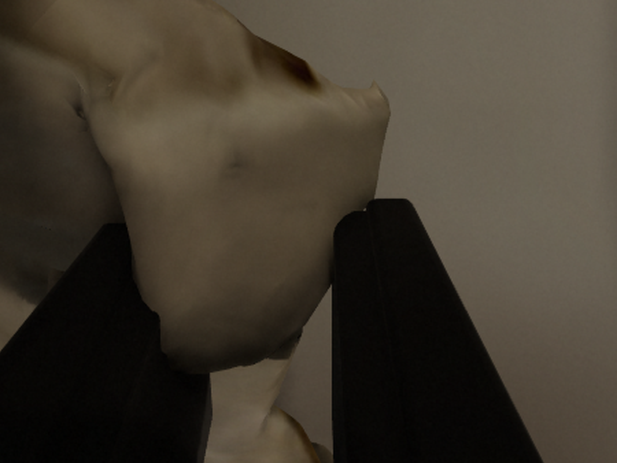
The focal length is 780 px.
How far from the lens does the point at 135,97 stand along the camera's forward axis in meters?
0.056

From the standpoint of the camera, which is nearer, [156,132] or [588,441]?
[156,132]

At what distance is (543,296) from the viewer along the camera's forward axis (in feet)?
0.667

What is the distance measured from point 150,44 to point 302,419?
0.534 ft

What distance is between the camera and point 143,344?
0.160ft

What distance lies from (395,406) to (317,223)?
2.3 centimetres

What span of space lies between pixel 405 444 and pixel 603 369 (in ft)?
0.573

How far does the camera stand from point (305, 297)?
0.060 m

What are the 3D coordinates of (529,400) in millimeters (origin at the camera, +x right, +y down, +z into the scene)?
(57, 44, 202)

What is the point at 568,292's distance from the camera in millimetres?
202

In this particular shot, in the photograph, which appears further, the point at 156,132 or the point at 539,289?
the point at 539,289

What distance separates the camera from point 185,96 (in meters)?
0.058

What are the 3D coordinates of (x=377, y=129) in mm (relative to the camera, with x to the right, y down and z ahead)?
(6, -9, 73)

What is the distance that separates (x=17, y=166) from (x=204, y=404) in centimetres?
2.7

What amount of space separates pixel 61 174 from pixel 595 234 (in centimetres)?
16.5

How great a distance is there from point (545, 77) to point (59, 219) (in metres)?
0.154

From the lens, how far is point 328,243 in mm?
64

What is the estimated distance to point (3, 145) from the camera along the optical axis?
0.061m

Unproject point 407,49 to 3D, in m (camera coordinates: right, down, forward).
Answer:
(0.025, -0.045, 0.195)

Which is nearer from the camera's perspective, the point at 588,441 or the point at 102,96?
the point at 102,96

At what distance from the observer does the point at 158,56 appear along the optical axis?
0.198 ft
